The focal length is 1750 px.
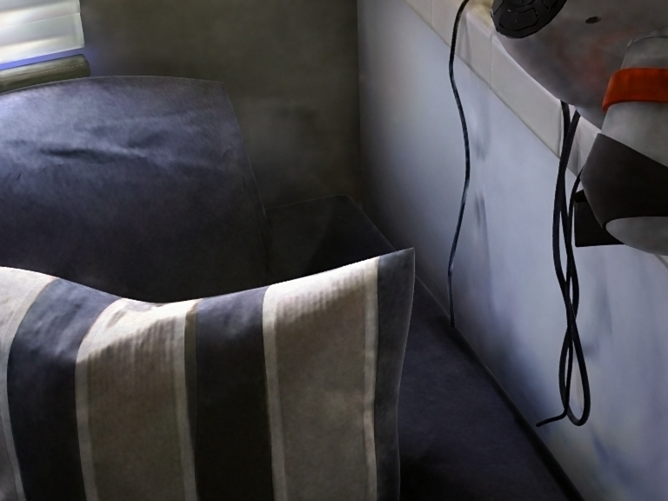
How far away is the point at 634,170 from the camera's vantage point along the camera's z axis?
100.3 cm

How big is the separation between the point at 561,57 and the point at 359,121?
1.14 metres

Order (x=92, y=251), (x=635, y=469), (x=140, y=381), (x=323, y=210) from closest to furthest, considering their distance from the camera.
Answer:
1. (x=140, y=381)
2. (x=635, y=469)
3. (x=92, y=251)
4. (x=323, y=210)

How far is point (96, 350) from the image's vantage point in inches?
60.00

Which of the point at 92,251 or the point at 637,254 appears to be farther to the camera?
the point at 92,251

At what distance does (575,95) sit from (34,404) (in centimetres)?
64.0

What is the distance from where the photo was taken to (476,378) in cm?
175.8

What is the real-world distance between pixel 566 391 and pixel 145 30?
72.4cm

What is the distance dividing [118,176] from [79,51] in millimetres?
208

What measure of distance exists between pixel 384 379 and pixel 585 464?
0.29m

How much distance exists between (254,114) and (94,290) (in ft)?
1.96

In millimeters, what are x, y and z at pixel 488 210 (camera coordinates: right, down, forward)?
(161, -41, 1836)

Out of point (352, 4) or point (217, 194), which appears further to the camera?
point (352, 4)

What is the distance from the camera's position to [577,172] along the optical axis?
1.57 metres

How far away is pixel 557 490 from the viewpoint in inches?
63.42

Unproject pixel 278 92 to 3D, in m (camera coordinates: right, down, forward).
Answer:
(-0.067, -0.193, 2.141)

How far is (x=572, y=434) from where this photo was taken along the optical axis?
1738 millimetres

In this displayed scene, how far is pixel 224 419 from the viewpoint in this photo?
1507mm

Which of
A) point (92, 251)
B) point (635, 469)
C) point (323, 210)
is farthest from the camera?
point (323, 210)

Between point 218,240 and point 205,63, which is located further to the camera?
point 205,63

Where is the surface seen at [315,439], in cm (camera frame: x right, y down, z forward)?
(-1.6, 16.4, 152.0)

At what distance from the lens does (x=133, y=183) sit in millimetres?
1901

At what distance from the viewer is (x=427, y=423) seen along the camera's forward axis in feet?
5.58
